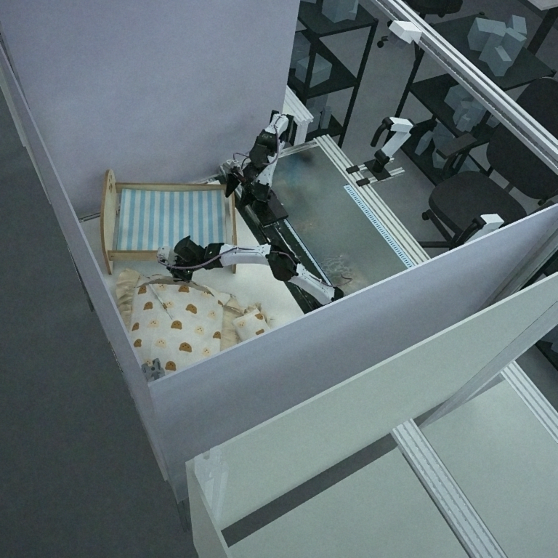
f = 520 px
<question>Compared with the spot at pixel (293,259), is the spot at pixel (368,271) farther from the camera?</question>
<answer>Yes</answer>
<question>Check whether the distance from the camera to the spot at pixel (155,341) exceeds 2.3 meters.</question>
<answer>No</answer>
<question>Need to know if the spot at pixel (268,240) is further from the camera than the spot at pixel (318,139).</question>
<answer>No</answer>
<question>Measured from the camera, is the spot at pixel (298,224) farther than the spot at pixel (175,344)?</question>
<answer>Yes</answer>
<question>How far is the spot at pixel (155,341) away from the spot at pixel (293,259)? Measure in meters. A rough figure will do. Digits only.</question>
<answer>0.5</answer>
